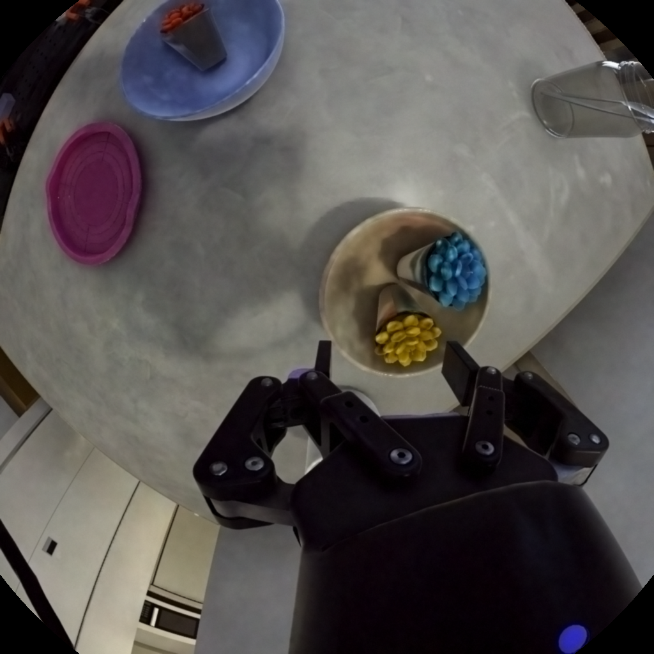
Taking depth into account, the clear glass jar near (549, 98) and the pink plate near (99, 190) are 51.6 cm apart.
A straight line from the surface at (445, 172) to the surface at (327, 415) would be 26.7 cm long.
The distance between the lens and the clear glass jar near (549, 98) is 15.8 cm.
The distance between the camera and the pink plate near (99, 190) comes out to 23.3 cm.
